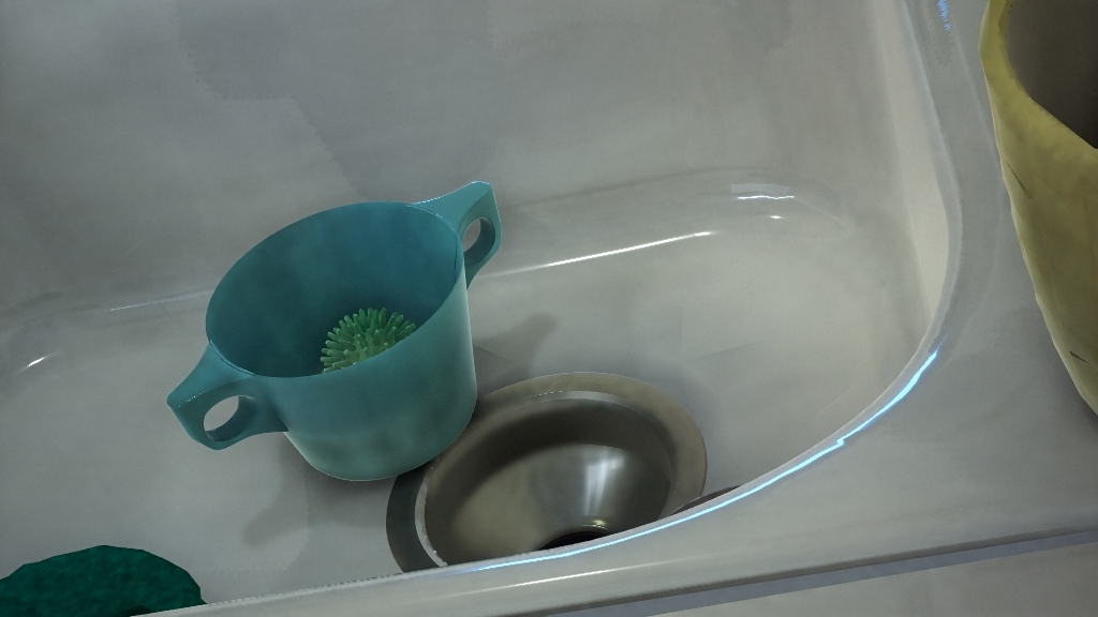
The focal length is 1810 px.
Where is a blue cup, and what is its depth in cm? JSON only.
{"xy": [425, 400], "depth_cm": 63.2}
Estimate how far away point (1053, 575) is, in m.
0.293
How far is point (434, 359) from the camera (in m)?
0.624
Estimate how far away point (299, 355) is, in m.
0.690
